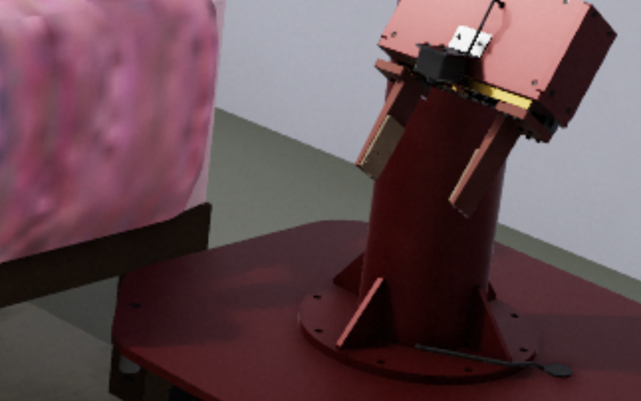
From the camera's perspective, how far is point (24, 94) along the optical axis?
2017mm

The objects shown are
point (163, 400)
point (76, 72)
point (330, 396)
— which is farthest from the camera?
point (163, 400)

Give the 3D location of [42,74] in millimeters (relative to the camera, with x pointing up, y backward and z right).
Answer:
(126, -2027, -277)

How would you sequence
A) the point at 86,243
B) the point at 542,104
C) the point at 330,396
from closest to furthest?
the point at 542,104 < the point at 330,396 < the point at 86,243

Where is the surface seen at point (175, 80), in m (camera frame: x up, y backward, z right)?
(0.129, -2.167, -0.155)

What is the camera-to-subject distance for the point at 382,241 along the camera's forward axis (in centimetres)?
201.4

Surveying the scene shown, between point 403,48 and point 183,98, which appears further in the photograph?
point 183,98

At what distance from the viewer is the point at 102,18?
82.01 inches

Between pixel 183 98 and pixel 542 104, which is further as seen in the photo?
pixel 183 98

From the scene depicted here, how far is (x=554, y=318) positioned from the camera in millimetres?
2165

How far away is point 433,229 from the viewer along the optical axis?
6.503 ft

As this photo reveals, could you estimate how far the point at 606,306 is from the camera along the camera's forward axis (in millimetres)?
2213

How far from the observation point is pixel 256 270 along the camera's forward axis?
219.8 cm

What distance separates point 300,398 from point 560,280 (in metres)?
0.468

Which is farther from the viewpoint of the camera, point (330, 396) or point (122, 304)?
point (122, 304)

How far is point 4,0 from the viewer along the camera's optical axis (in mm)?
2032

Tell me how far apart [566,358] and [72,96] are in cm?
57.2

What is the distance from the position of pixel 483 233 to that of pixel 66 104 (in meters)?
0.443

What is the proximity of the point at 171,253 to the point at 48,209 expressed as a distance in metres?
0.248

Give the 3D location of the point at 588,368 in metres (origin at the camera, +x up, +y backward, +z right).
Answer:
(-0.171, -2.051, 0.273)

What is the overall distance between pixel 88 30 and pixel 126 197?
0.208m

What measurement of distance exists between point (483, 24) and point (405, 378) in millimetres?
725

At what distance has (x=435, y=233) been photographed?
6.507ft
